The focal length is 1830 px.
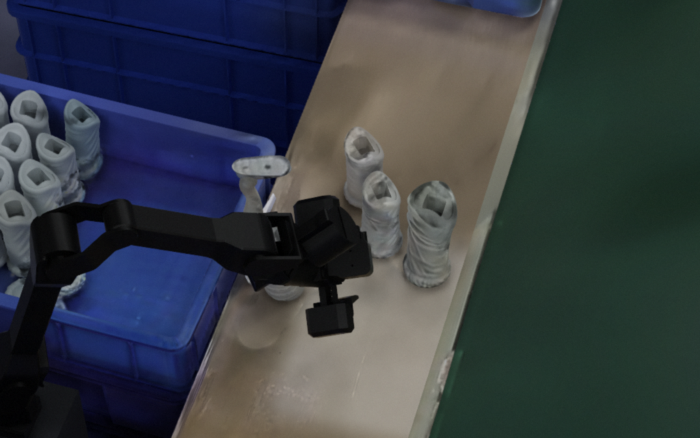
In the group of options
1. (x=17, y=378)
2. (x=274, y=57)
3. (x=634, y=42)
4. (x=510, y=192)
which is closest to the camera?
(x=17, y=378)

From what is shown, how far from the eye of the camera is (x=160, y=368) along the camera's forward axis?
2.602 meters

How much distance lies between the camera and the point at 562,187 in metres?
2.790

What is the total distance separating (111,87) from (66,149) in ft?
2.415

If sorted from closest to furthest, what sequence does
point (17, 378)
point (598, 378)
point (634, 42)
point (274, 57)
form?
point (17, 378), point (598, 378), point (634, 42), point (274, 57)

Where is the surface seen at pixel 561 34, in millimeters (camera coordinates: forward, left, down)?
(2982, -345, -300)

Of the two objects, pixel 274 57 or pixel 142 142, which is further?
pixel 274 57

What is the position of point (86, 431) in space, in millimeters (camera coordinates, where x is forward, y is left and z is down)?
(2645, 381, 307)

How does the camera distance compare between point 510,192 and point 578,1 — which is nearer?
point 510,192

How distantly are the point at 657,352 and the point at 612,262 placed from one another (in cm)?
16.5

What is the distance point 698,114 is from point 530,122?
10.46 inches

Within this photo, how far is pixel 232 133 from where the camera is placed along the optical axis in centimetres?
277.6

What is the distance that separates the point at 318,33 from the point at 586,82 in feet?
1.748

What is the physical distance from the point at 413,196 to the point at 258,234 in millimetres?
352

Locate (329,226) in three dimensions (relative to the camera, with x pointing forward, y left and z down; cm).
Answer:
(232.4, 2.6, 0.9)

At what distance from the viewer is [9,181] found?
2.726 m

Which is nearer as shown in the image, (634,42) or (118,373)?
(118,373)

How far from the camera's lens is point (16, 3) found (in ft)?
10.939

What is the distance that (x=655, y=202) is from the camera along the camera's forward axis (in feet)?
9.104

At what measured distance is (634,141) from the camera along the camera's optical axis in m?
2.847

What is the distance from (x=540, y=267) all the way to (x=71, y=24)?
110.1cm

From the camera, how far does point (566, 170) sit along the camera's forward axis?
2.811m

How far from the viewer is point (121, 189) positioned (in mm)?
2857
